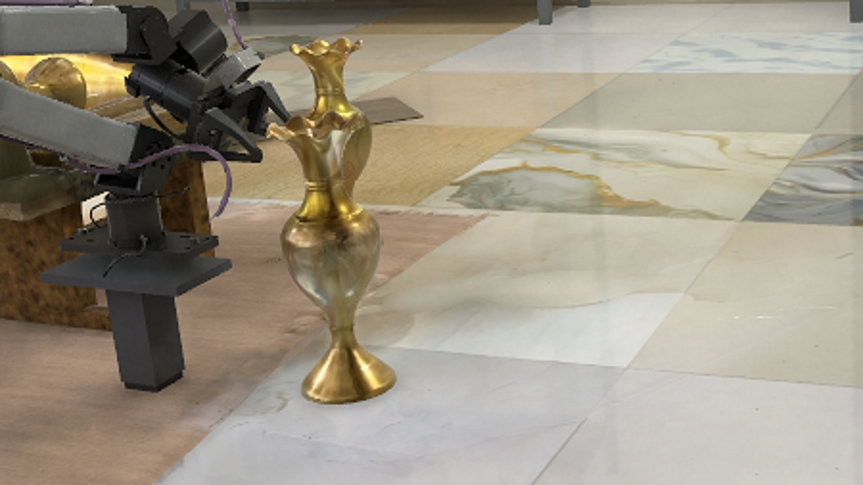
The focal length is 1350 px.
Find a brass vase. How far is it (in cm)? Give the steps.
Position in the image: (336, 271)
Edges: (315, 121), (351, 402)
Size in pixels = √((351 - 315)² + (402 - 121)²) = 283 px
Real size ≈ 33.9 cm
Distance from the camera = focal length · real size / size in pixels = 1350 · 33.9 / 283 = 161.7 cm
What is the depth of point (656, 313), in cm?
182.5
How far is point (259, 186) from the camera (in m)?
2.612
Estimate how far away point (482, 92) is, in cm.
335.4
